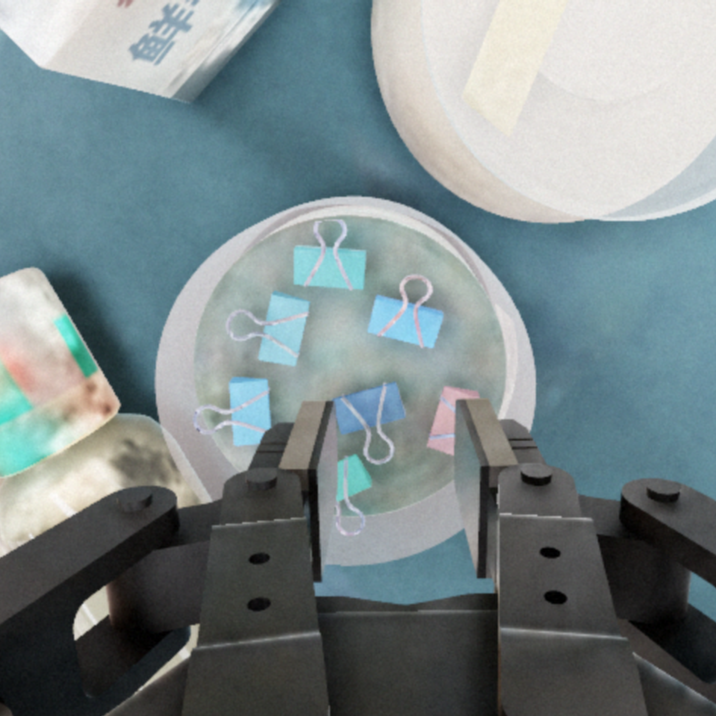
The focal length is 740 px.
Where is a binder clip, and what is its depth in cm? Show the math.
Location: (400, 326)
Endpoints: (375, 300), (443, 317)
Size in pixels = √((443 - 375)² + (317 - 300)²) = 70 px
Physical size ≈ 1.9 cm
Distance = focal length · physical size / size in pixels = 740 · 1.9 / 70 = 20.1 cm
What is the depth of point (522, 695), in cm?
6.2
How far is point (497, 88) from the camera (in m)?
0.179
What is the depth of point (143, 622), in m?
0.110
